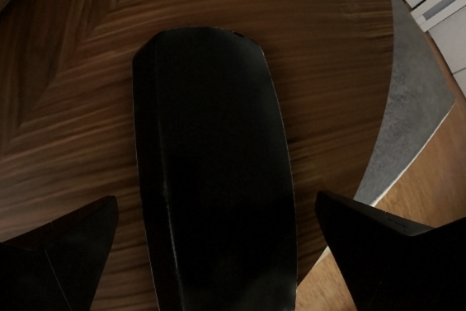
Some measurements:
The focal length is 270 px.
**Question:** How far does the hand have to reach forward to get level with the spot at (58, 37)?
**Answer:** 51 mm

**Question:** What is the distance that the fingertips are from the spot at (370, 151)?
**Answer:** 102 mm

**Question:** How much left-right adjustment before the fingers are lined up with the spot at (116, 170)?
**Answer:** 49 mm left

**Question:** Along the tool's pointing axis, how far past the tip is the spot at (116, 170)?
**Answer:** 21 mm

